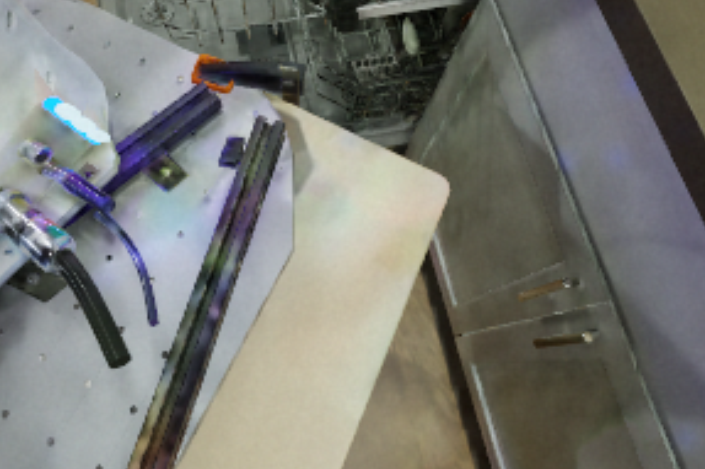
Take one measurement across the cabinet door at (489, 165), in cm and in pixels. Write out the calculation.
Real size ≈ 41.9 cm
Edges: (456, 49), (533, 318)
Size in pixels = sqrt((533 - 456)^2 + (318 - 49)^2) = 280 px
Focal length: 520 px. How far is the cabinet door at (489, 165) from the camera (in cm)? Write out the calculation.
Depth = focal length * real size / size in pixels = 520 * 41.9 / 280 = 77.8 cm
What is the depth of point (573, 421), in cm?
69.1
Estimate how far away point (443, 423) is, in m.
1.142
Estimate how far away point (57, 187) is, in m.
0.390
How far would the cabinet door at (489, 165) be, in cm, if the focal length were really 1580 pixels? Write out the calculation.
Depth = focal length * real size / size in pixels = 1580 * 41.9 / 280 = 236.4 cm
